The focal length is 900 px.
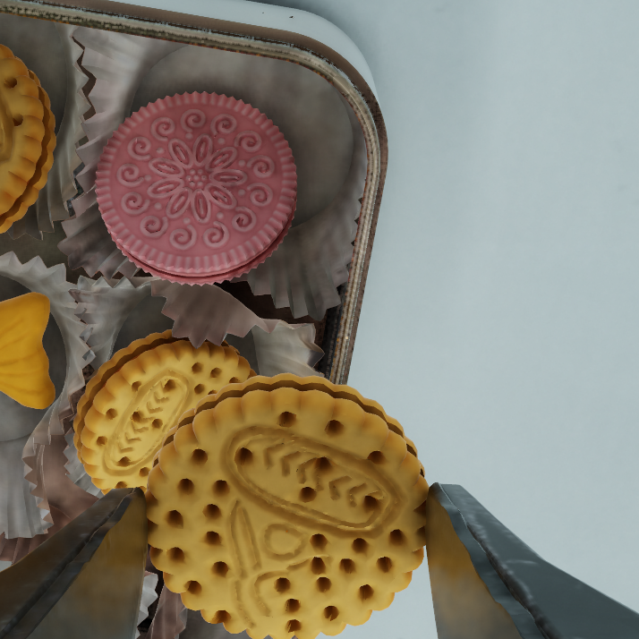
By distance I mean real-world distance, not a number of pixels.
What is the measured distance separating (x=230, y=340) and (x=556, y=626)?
0.533ft

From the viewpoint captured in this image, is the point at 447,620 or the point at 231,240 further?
the point at 231,240

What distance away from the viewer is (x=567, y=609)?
0.300 ft

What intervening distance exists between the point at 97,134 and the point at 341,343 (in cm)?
7.2

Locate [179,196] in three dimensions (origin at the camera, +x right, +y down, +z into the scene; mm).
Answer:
(-31, -27, 198)

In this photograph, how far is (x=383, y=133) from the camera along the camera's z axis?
16.8 centimetres

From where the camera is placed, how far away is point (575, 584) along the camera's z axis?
99 mm

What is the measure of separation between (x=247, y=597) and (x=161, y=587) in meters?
0.13

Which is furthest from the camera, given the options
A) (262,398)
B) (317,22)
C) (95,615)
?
(317,22)

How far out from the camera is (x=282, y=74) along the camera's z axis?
0.704 ft

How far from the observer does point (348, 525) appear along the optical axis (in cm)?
14.7

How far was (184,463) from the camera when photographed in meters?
0.14

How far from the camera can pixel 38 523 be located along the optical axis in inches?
9.48

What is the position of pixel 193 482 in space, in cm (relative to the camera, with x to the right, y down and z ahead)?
(-2.0, 2.6, 14.4)

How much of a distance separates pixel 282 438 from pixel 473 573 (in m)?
0.04

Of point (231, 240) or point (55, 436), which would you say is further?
point (55, 436)

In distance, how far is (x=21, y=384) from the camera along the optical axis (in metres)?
0.22

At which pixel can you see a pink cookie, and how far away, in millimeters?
(208, 175), 200 millimeters
